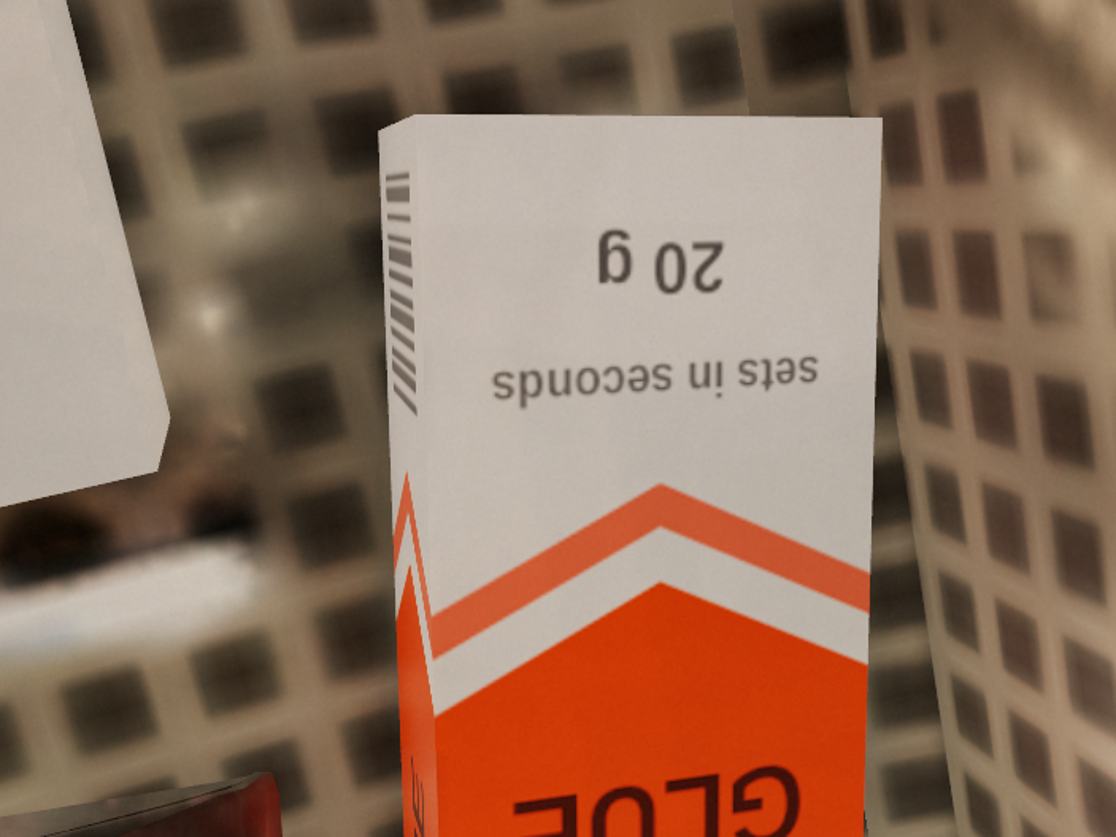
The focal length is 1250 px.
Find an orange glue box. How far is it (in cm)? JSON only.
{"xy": [570, 304], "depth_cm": 9.6}
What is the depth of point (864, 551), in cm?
10.6
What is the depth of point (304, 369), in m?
0.114
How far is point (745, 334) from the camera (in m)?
0.100
